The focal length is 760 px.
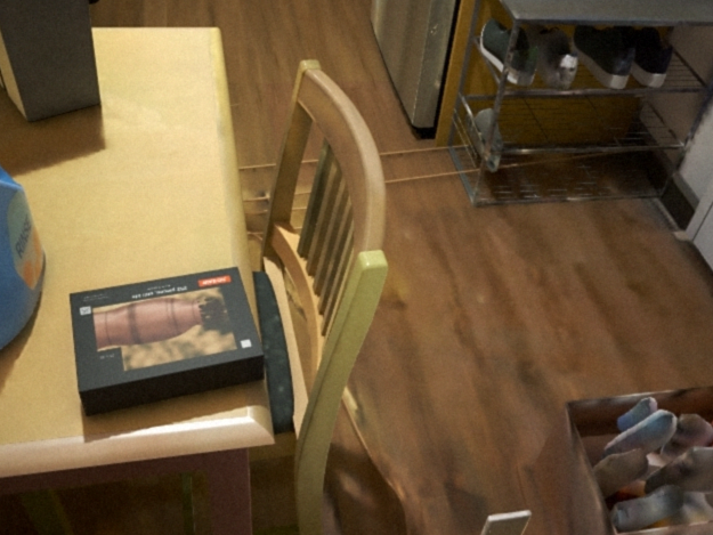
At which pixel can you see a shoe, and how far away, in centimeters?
(607, 64), 211.0 centimeters

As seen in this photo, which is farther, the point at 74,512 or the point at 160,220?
the point at 74,512

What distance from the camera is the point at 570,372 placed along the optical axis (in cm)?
192.3

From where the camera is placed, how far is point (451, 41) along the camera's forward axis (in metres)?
2.33

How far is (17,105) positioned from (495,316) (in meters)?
1.29

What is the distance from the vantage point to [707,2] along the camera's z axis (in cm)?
209.8

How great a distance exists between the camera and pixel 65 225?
40.70 inches

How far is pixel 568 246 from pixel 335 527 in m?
1.14

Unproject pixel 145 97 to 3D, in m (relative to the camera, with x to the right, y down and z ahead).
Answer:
(-0.344, -0.277, 1.260)

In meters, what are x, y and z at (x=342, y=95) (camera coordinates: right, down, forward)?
(-0.020, -0.255, 1.132)

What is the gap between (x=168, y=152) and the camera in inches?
45.81

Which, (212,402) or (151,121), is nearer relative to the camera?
(212,402)

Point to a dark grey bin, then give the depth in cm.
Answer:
(51, 41), 112.0 cm

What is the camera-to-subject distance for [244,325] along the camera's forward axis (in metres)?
0.87

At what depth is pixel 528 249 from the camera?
223.9 cm

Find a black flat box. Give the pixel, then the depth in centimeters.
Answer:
(156,346), 84.0 centimeters

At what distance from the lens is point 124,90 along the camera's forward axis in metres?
1.27

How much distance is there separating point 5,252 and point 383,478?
3.404 feet

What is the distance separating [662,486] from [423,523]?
51.6cm

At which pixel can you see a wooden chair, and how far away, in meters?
(347, 251), 1.083 meters

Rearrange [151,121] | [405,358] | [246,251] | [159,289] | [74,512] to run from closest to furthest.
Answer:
[159,289], [246,251], [151,121], [74,512], [405,358]
